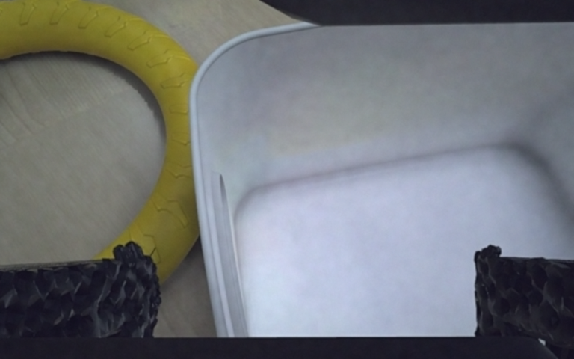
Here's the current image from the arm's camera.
For pixel (1, 69) versus pixel (443, 113), the deeper object is pixel (1, 69).
From the camera's viewpoint, the farther of pixel (314, 134) and pixel (106, 72) is pixel (106, 72).
Between pixel (438, 172) and pixel (160, 8), the one more in the foreground is pixel (438, 172).
Pixel (321, 310) appears at a camera distance of 30.8 cm.
Taking depth into account, pixel (438, 172) and pixel (1, 69) are 35.9 cm apart.
The actual distance between pixel (106, 72) and pixel (321, 310) is close to 25.9 cm.
